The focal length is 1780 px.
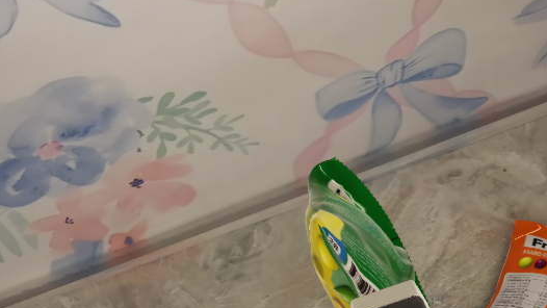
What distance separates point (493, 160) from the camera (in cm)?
158.2

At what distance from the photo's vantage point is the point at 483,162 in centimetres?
158.2

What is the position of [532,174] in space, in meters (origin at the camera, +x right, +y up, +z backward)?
(0.228, -0.018, -1.568)

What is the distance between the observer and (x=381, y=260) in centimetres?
89.0

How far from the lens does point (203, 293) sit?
5.024 ft

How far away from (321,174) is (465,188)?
0.62 meters

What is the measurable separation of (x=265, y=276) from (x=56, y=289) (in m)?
0.18

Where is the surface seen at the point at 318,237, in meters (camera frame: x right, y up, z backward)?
(0.022, -0.041, -0.870)

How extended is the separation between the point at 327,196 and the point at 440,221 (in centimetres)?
63.2

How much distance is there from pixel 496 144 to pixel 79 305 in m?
0.40

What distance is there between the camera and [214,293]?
5.020 ft

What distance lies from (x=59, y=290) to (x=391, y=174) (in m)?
0.31

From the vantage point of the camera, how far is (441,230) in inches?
60.75

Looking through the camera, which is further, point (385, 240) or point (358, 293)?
point (385, 240)

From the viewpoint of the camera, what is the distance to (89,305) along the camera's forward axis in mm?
1538

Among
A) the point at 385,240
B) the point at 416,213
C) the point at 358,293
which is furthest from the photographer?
the point at 416,213

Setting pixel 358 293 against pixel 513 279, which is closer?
pixel 358 293

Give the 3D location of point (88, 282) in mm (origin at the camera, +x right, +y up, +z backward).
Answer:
(-161, -112, -1552)

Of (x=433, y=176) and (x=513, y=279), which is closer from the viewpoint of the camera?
(x=513, y=279)

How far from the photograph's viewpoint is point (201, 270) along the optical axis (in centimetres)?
154.7

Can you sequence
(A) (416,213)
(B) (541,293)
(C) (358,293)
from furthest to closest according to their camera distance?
(A) (416,213), (B) (541,293), (C) (358,293)

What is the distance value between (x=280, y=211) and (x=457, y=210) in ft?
0.51

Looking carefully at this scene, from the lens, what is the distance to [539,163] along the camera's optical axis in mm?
1574
